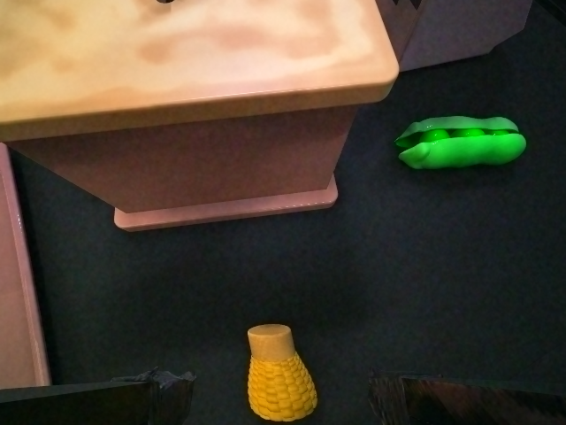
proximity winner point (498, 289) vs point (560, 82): Point (498, 289).
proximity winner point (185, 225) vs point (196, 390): Point (196, 390).
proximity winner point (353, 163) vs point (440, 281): Point (440, 281).
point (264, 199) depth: 17 cm.
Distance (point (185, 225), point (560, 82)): 32 cm.
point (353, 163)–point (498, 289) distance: 12 cm.
